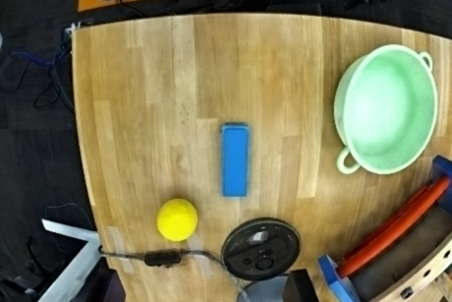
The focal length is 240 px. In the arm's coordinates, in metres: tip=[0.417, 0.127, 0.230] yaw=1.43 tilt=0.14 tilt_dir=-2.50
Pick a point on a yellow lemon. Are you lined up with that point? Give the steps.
Yellow lemon: at (179, 219)
Going straight down, the gripper lands at: (222, 143)
Error right in the picture ≈ -0.048 m
Error up in the picture ≈ -0.087 m
Picture right, in the arm's axes = (cos(yaw), sin(yaw)) = (cos(1.43), sin(1.43)) = (0.140, 0.990)
Picture up, in the arm's axes = (-sin(yaw), cos(yaw)) = (-0.990, 0.140)
Move = error right * picture right + error up * picture up = -0.048 * (0.140, 0.990) + (-0.087) * (-0.990, 0.140) = (0.079, -0.060) m
New position = tip + move = (0.417, 0.127) + (0.079, -0.060) = (0.496, 0.067) m
Length of the move = sqrt(0.079^2 + (-0.060)^2) = 0.099 m
Lined up (within 0.02 m)? 0.099 >= 0.02, so no
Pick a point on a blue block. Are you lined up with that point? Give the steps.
Blue block: at (237, 181)
Going straight down, the gripper lands at: (222, 143)
Error right in the picture ≈ 0.021 m
Error up in the picture ≈ -0.046 m
Picture right, in the arm's axes = (cos(yaw), sin(yaw)) = (cos(1.43), sin(1.43)) = (0.140, 0.990)
Picture up, in the arm's axes = (-sin(yaw), cos(yaw)) = (-0.990, 0.140)
Move = error right * picture right + error up * picture up = 0.021 * (0.140, 0.990) + (-0.046) * (-0.990, 0.140) = (0.048, 0.014) m
New position = tip + move = (0.417, 0.127) + (0.048, 0.014) = (0.465, 0.141) m
Length of the move = sqrt(0.048^2 + 0.014^2) = 0.050 m
Lined up (within 0.02 m)? 0.050 >= 0.02, so no
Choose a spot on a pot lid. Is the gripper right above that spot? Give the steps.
Pot lid: at (272, 250)
Going straight down, the gripper lands at: (222, 143)
Error right in the picture ≈ 0.077 m
Error up in the picture ≈ -0.151 m
Picture right, in the arm's axes = (cos(yaw), sin(yaw)) = (cos(1.43), sin(1.43)) = (0.140, 0.990)
Picture up, in the arm's axes = (-sin(yaw), cos(yaw)) = (-0.990, 0.140)
Move = error right * picture right + error up * picture up = 0.077 * (0.140, 0.990) + (-0.151) * (-0.990, 0.140) = (0.160, 0.055) m
New position = tip + move = (0.417, 0.127) + (0.160, 0.055) = (0.577, 0.182) m
Length of the move = sqrt(0.160^2 + 0.055^2) = 0.169 m
Lined up (within 0.02 m)? 0.169 >= 0.02, so no
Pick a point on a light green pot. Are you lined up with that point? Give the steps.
Light green pot: at (387, 80)
Going straight down, the gripper lands at: (222, 143)
Error right in the picture ≈ 0.229 m
Error up in the picture ≈ 0.091 m
Picture right, in the arm's axes = (cos(yaw), sin(yaw)) = (cos(1.43), sin(1.43)) = (0.140, 0.990)
Picture up, in the arm's axes = (-sin(yaw), cos(yaw)) = (-0.990, 0.140)
Move = error right * picture right + error up * picture up = 0.229 * (0.140, 0.990) + 0.091 * (-0.990, 0.140) = (-0.058, 0.239) m
New position = tip + move = (0.417, 0.127) + (-0.058, 0.239) = (0.359, 0.366) m
Length of the move = sqrt((-0.058)^2 + 0.239^2) = 0.246 m
Lined up (within 0.02 m)? 0.246 >= 0.02, so no
